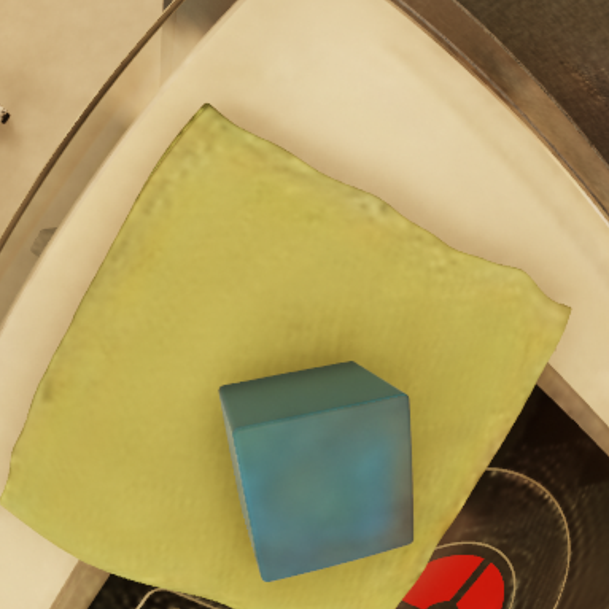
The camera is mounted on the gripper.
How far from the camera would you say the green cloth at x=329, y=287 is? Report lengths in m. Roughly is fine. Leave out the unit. 0.11
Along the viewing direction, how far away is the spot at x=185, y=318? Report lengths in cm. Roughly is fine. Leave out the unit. 10
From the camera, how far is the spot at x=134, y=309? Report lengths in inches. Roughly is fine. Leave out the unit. 4
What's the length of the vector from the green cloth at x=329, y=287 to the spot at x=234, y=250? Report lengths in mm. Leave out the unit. 21
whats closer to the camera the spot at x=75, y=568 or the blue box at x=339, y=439 blue box at x=339, y=439
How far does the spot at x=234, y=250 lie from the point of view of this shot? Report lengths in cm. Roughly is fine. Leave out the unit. 10
